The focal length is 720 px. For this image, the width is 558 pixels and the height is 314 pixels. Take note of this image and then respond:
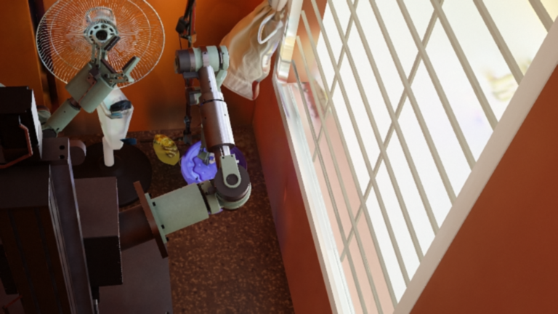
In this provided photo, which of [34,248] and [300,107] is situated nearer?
[34,248]

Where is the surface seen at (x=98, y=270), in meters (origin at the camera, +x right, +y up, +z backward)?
(-0.425, -0.266, -1.699)

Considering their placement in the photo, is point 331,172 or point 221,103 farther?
point 331,172

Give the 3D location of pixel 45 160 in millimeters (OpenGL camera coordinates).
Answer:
(-377, -6, -1165)

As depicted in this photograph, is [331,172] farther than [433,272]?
Yes

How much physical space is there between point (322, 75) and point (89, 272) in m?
0.85

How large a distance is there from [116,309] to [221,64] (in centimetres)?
73.9

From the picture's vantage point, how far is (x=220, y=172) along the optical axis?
171.9 centimetres

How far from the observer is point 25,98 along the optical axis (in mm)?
1094

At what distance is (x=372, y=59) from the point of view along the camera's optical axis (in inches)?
66.07

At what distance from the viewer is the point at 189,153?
2556mm

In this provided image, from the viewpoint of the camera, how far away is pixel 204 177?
250.1 cm

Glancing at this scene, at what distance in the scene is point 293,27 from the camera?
2267mm

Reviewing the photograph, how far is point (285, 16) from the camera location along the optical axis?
2.27 meters

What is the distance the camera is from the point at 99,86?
1880 millimetres

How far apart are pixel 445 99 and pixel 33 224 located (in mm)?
750

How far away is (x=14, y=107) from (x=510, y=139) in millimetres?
730
